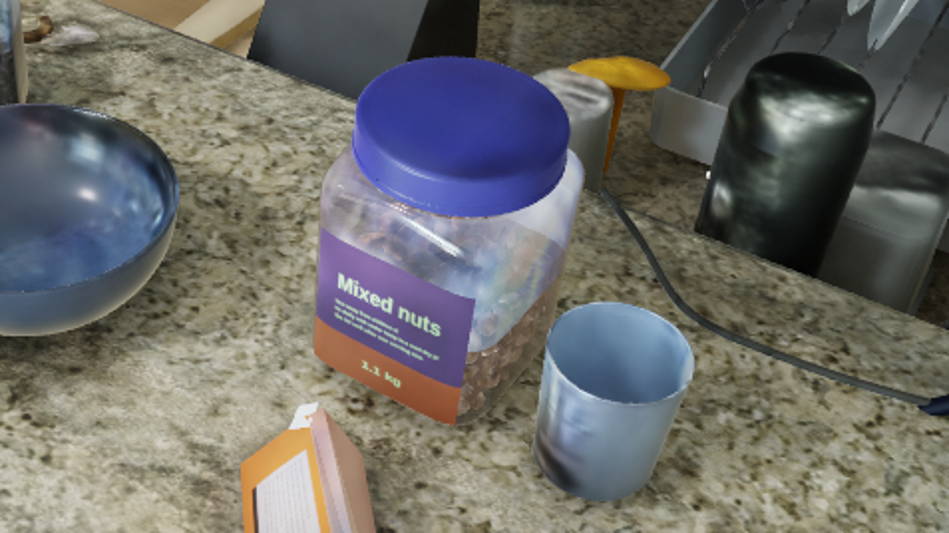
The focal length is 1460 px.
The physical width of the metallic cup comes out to 7.2 centimetres.
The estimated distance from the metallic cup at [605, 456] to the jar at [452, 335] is 10.4 centimetres.
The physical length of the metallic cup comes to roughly 10.9 centimetres.
